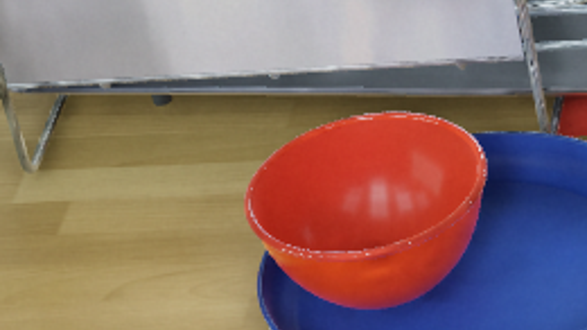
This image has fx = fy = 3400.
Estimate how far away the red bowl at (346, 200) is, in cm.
150.5
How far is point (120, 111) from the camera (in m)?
1.68
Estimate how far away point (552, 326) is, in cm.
148.9
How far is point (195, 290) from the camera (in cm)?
155.5
